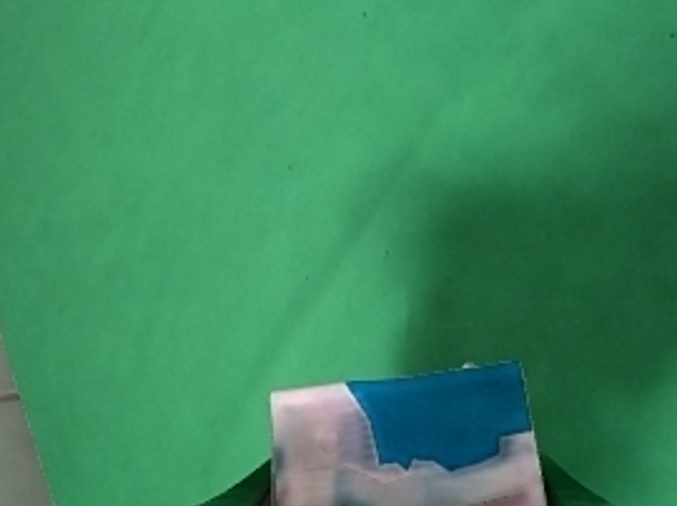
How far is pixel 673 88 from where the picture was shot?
0.244 m

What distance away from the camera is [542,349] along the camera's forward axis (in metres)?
0.278

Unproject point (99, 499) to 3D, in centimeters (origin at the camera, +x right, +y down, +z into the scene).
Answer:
(-13.5, 14.0, 45.9)

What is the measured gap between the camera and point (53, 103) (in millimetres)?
520

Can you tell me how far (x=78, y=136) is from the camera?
497 mm

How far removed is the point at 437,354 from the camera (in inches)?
12.17

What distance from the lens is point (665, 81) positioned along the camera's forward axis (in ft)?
0.805

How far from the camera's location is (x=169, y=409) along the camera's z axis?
42.2cm

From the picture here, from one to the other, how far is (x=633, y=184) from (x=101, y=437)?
34.8 centimetres

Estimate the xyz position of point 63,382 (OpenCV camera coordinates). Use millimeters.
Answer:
(-169, 77, 491)

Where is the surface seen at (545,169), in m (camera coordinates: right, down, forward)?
(0.084, -0.034, 0.277)

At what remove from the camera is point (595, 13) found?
0.866ft

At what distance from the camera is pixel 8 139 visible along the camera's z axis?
0.557 m
